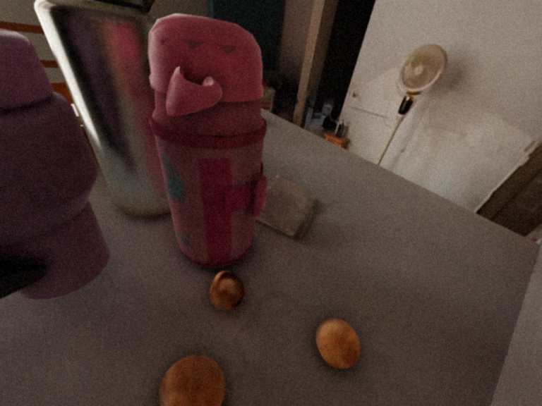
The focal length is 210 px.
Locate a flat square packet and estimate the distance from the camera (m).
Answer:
(287, 207), 0.293 m

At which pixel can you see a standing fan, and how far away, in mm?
(422, 70), 1424 mm

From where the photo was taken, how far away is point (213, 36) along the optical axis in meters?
0.114

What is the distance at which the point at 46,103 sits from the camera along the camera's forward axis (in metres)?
0.110

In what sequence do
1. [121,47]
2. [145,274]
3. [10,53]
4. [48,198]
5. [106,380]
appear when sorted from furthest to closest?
1. [145,274]
2. [121,47]
3. [106,380]
4. [48,198]
5. [10,53]

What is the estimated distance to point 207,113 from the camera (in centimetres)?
13.2

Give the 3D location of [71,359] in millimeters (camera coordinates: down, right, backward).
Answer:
(113, -144, -151)

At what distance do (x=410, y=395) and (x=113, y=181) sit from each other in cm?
34.1

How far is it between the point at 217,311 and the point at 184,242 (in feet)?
0.233

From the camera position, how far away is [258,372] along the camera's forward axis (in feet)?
0.520

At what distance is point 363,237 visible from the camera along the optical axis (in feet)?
0.961

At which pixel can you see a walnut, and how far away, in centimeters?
[338, 332], 16.6 centimeters

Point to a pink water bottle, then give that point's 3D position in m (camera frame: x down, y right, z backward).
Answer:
(206, 189), at (-0.010, -0.049, -0.160)

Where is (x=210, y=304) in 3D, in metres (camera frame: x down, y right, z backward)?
(0.094, -0.056, -0.194)

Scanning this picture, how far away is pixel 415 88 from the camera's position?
149.7 cm

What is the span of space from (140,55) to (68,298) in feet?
0.725

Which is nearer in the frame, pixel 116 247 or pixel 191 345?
pixel 191 345

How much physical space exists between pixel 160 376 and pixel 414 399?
188mm

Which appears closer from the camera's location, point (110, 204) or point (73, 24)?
point (73, 24)

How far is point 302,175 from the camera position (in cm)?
41.3

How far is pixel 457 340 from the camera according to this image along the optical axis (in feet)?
0.643
